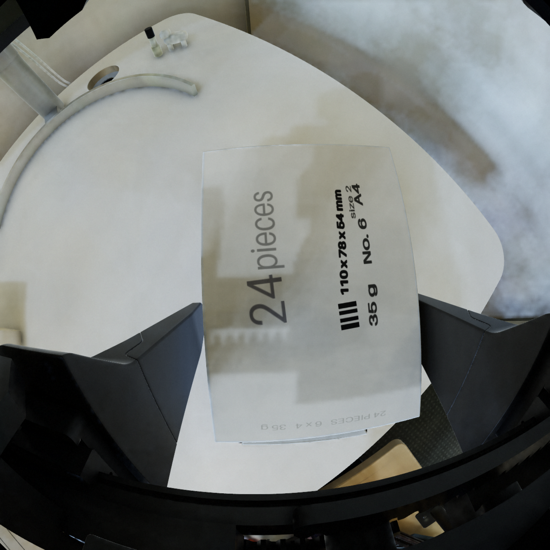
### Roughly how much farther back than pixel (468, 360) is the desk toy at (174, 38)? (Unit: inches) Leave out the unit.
8.3

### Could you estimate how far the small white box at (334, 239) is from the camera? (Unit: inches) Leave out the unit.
3.5

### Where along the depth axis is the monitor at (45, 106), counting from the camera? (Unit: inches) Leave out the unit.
9.8

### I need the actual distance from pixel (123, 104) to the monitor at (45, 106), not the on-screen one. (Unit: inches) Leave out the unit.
6.2

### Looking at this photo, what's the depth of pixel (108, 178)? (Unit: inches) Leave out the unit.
10.4

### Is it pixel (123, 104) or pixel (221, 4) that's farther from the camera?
pixel (221, 4)

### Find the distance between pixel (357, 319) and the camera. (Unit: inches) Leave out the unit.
3.4

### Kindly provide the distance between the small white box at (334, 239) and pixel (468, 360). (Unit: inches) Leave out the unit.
2.4

